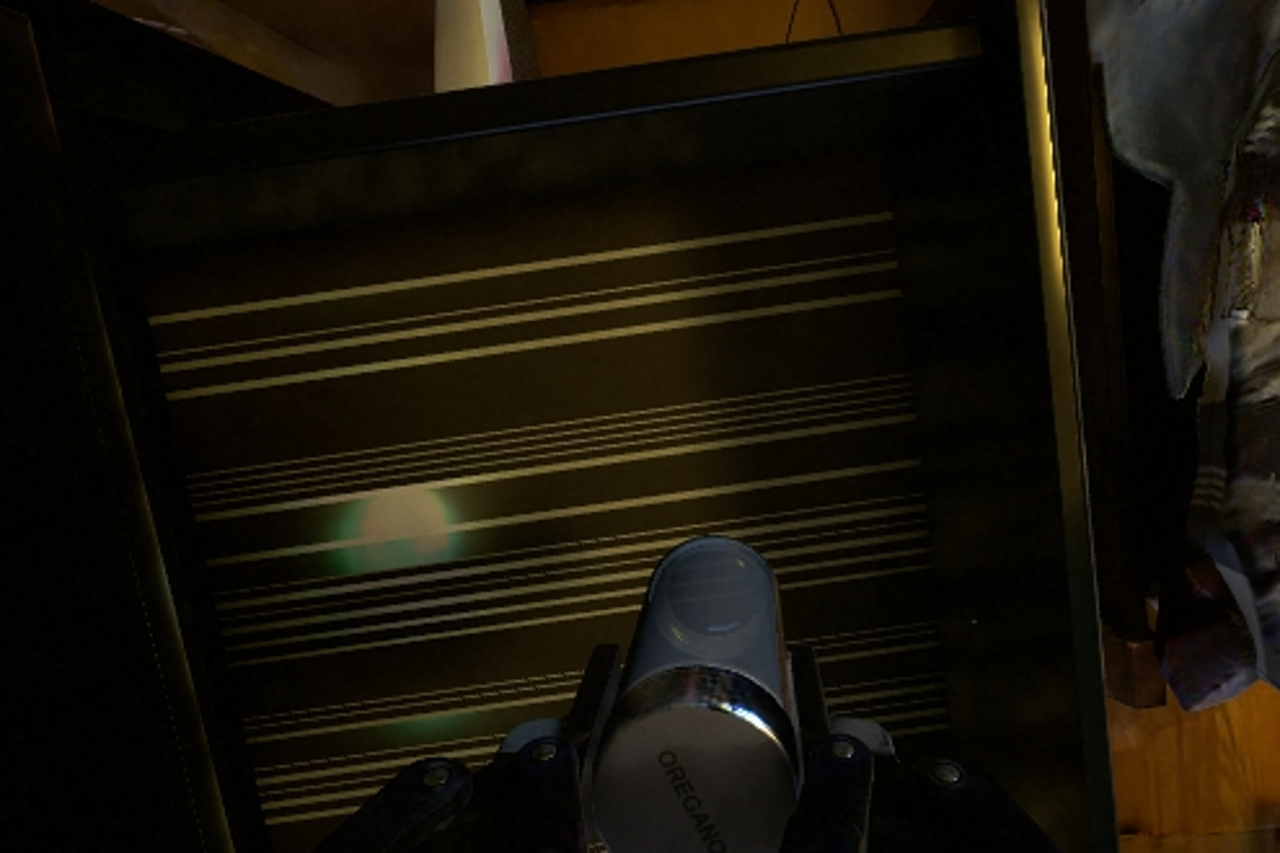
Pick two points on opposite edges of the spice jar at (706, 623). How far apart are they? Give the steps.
Real size ≈ 4.0 cm
Edges: (636, 621), (783, 627)
Apparent size = √((783 − 636)² + (627 − 621)²) = 147 px
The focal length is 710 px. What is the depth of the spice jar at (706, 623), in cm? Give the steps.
Distance from the camera = focal length × real size ÷ apparent size = 710 × 4.0 ÷ 147 = 19.3 cm
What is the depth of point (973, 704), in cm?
33.3
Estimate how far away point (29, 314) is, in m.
0.16
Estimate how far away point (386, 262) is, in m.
0.35
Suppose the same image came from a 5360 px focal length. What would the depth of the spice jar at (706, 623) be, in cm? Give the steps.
Distance from the camera = focal length × real size ÷ apparent size = 5360 × 4.0 ÷ 147 = 145.9 cm
